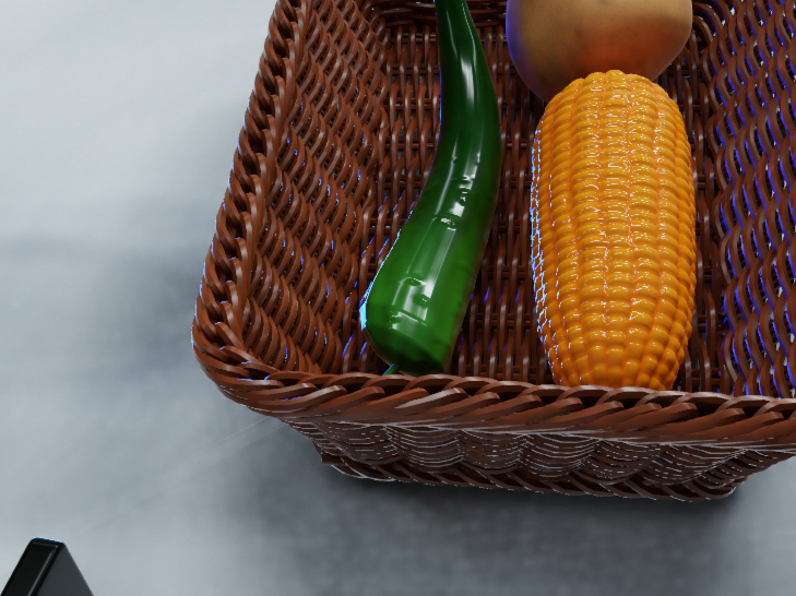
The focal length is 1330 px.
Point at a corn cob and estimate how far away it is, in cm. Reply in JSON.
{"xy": [613, 262], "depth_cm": 38.6}
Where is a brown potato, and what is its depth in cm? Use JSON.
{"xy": [570, 23], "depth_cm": 46.2}
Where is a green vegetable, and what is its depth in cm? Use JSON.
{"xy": [466, 189], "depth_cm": 44.1}
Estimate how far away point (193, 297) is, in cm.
47.1
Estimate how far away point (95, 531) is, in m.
0.403
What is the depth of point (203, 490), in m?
0.410
